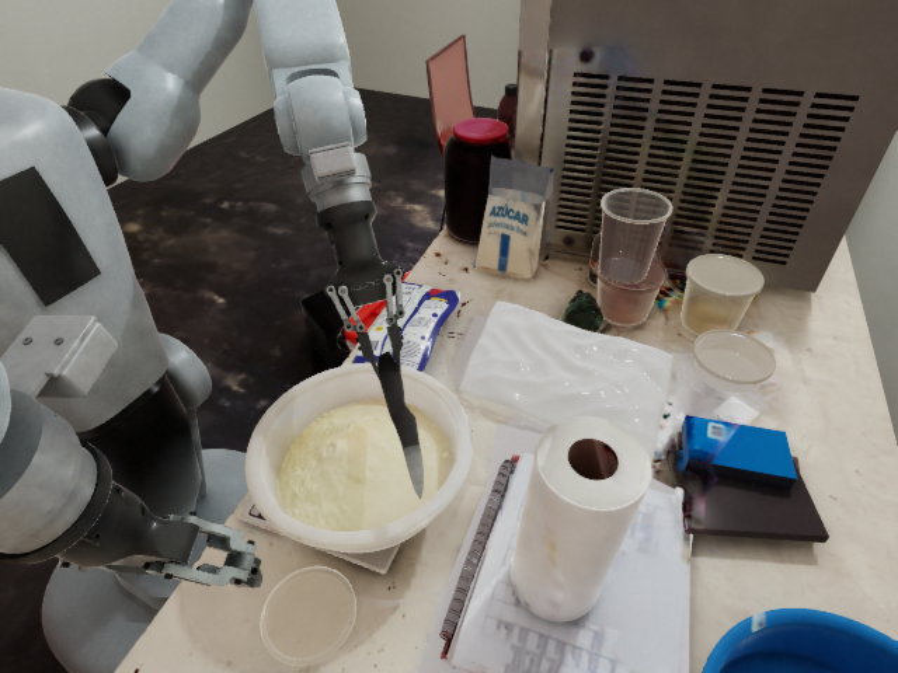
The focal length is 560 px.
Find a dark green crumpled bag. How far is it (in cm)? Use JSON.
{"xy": [581, 307], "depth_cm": 95.9}
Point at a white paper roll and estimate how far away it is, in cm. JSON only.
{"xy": [584, 494], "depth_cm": 46.2}
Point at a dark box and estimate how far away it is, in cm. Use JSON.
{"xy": [709, 511], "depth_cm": 67.7}
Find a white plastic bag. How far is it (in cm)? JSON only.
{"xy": [515, 345], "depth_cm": 89.9}
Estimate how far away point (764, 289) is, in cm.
104.8
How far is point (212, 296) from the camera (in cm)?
238.4
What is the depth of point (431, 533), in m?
0.704
